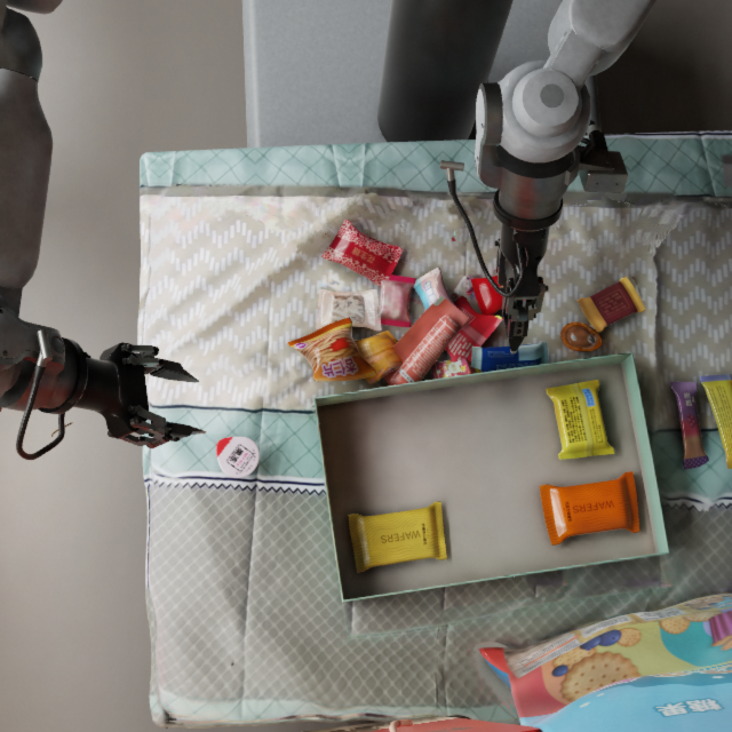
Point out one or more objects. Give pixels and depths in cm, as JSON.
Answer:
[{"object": "pale green open box", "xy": [430, 426], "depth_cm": 149.4}, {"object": "long salmon pink packet", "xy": [415, 350], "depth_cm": 149.8}, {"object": "white lid jelly cup", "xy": [240, 461], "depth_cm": 145.8}, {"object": "yellow snack packet", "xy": [567, 400], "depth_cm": 148.6}, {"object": "orange biscuit packet", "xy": [597, 500], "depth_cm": 146.4}, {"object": "yellow wavy biscuit packet", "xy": [396, 534], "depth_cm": 145.8}]

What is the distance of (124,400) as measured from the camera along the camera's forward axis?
1285 millimetres

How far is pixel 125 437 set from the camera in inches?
51.36

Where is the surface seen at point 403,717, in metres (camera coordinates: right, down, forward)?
(0.040, 0.374, 1.418)

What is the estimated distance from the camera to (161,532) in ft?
4.829

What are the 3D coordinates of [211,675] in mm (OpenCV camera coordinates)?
(-168, 334, 1440)

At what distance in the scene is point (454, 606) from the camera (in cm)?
146.3

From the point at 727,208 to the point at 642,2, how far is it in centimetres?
40.3

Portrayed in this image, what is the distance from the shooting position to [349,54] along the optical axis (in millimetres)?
1794

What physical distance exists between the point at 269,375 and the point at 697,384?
48.4cm

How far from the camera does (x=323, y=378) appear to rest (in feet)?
4.791

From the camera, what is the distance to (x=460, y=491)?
1.481 meters

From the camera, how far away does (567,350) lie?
4.976ft

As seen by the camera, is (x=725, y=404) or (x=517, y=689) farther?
(x=725, y=404)

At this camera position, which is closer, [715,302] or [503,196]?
[503,196]

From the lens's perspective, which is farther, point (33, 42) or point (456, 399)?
point (456, 399)

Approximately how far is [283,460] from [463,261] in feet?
1.016

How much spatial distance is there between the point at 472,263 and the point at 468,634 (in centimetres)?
41.9
